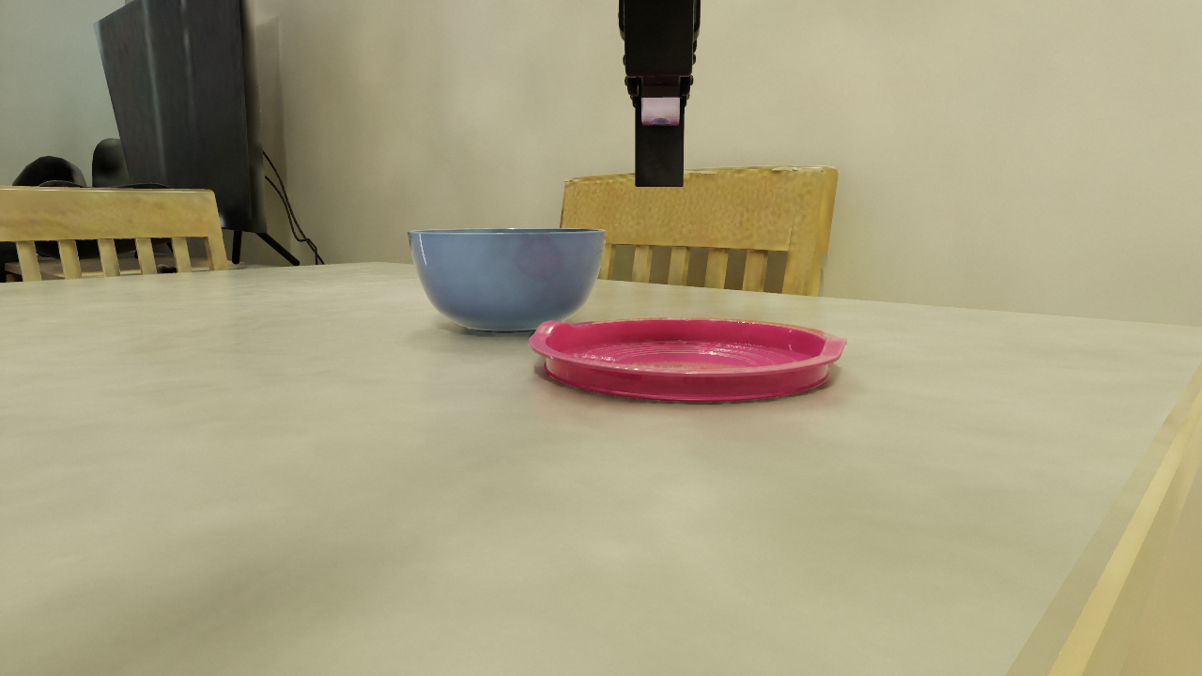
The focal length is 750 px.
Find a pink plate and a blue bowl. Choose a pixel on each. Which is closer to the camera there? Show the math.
Pink plate: at (653, 370), depth ≈ 33.8 cm
Blue bowl: at (537, 288), depth ≈ 51.5 cm
Comparison: 33.8 < 51.5
Closer: pink plate
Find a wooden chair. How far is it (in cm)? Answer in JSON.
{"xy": [31, 210], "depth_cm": 133.7}
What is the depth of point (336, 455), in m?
0.275
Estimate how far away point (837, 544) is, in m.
0.201
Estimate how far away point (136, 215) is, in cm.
146.4
